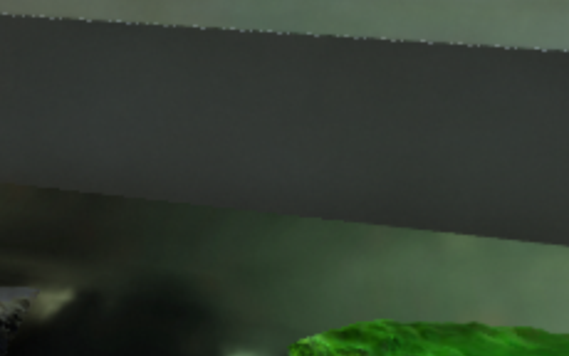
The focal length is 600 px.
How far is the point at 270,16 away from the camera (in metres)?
0.209

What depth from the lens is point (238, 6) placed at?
0.208 meters

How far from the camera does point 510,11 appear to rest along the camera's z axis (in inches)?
7.92

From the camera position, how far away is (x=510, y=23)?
20.3cm

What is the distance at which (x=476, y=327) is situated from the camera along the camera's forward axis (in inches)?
16.07

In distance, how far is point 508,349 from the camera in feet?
1.243

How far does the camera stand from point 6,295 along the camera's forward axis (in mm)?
475

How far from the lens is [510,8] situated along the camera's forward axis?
0.201 meters
